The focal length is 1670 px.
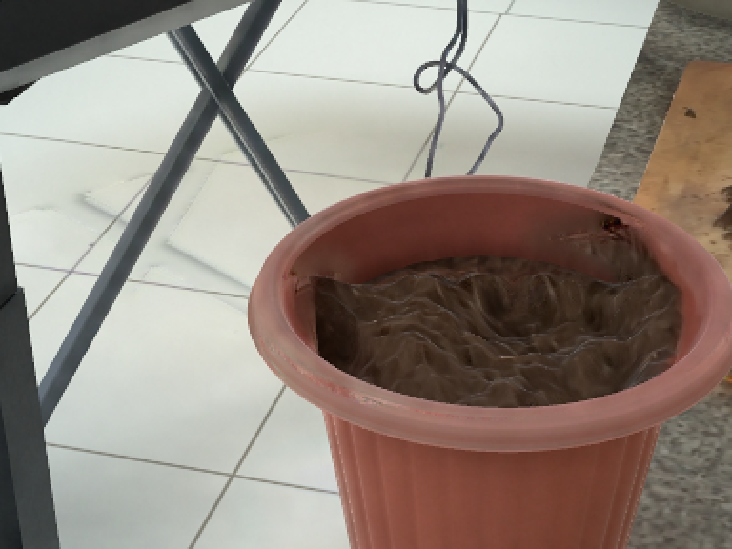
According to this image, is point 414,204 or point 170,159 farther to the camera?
point 170,159

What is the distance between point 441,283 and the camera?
2.028 ft

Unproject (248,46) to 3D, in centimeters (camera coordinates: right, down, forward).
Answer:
(-14.5, -28.3, 207.3)

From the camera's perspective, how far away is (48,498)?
118.4 centimetres

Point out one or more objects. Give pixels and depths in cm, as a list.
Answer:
- terracotta plastic flowerpot (427, 467): 54.6 cm

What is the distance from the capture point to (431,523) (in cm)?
56.1

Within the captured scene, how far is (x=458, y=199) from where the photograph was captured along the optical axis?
0.64 metres

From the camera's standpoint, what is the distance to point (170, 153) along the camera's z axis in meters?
2.10

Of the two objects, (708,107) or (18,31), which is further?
(708,107)

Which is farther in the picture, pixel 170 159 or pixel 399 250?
pixel 170 159

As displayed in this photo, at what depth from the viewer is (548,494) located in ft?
1.80

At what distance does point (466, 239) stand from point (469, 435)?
0.15m

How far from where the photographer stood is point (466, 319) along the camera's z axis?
1.996 ft

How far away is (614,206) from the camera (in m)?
0.63

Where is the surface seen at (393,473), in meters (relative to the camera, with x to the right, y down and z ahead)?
(0.009, 0.066, 0.556)

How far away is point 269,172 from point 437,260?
150.6cm

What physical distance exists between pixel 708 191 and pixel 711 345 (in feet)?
1.18

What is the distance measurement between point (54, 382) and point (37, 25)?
1.57 meters
